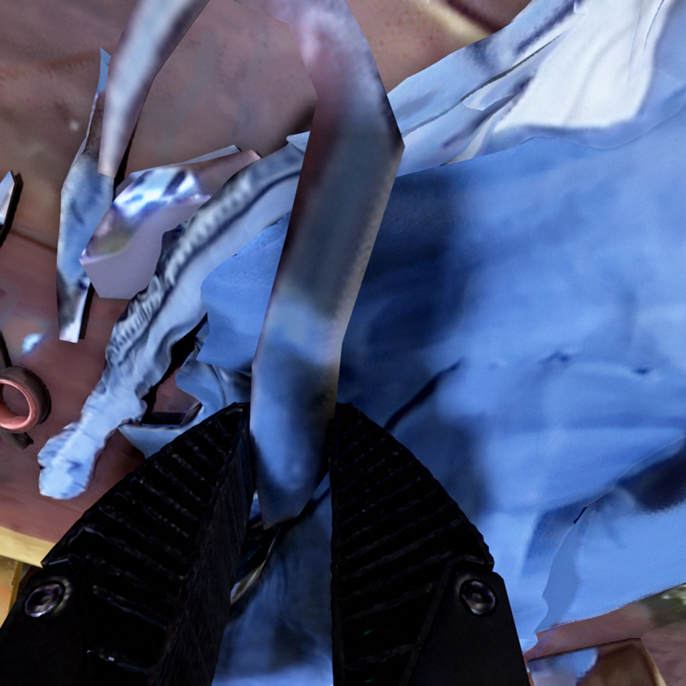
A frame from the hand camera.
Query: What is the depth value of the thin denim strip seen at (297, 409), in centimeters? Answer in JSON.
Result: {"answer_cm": 9.9}
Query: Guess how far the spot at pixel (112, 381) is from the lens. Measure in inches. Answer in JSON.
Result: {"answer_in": 8.1}
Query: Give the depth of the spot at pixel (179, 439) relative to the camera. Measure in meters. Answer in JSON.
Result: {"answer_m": 0.095}
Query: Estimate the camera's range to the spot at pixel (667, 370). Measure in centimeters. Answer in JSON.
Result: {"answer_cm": 15.8}
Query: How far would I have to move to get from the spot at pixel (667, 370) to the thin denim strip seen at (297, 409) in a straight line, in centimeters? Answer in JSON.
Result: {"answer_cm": 14.0}
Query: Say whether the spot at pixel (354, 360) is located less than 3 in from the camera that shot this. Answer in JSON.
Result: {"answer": false}
